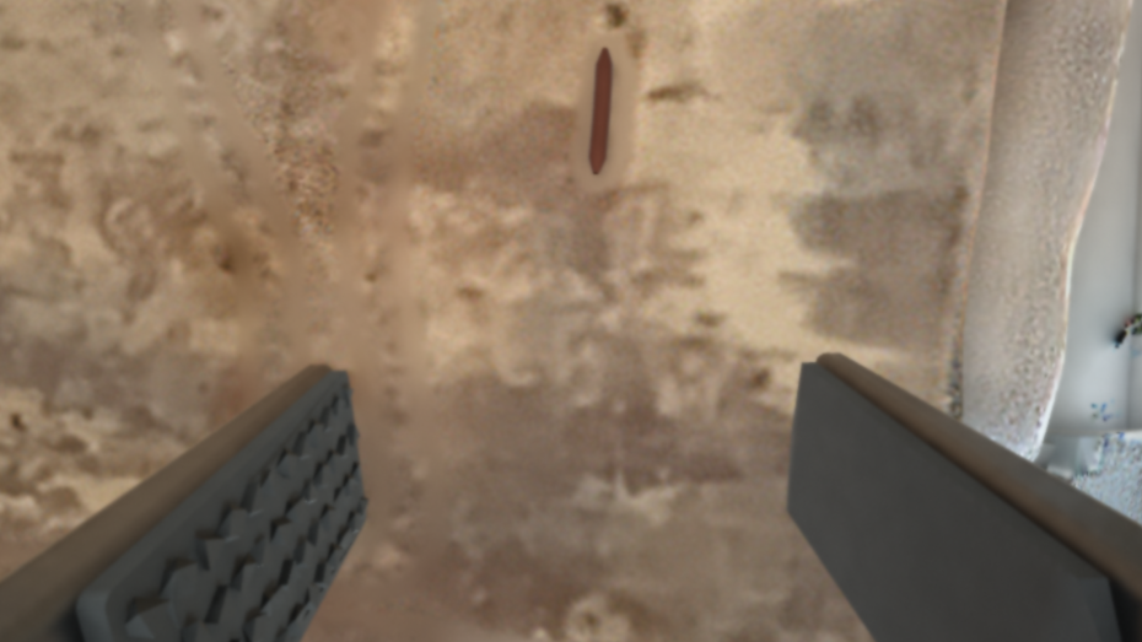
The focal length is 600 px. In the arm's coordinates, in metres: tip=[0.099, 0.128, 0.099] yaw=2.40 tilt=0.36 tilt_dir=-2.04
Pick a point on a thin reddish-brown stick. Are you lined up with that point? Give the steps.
Thin reddish-brown stick: at (607, 86)
Spot straight below the gripper: (595, 416)
Error right in the image ≈ 0.006 m
Error up in the image ≈ 0.085 m
Image right, in the arm's axes = (cos(yaw), sin(yaw)) = (cos(2.40), sin(2.40)) = (-0.737, 0.675)
Image up, in the arm's axes = (-sin(yaw), cos(yaw)) = (-0.675, -0.737)
Move = error right × image right + error up × image up = 0.006 × (-0.737, 0.675) + 0.085 × (-0.675, -0.737) = (-0.062, -0.059) m
Target = tip + move = (0.099, 0.128) + (-0.062, -0.059) = (0.037, 0.069) m
Length of the move = √((-0.062)² + (-0.059)²) = 0.086 m
Lined up (within 0.02 m)? 0.086 ≥ 0.02, so no
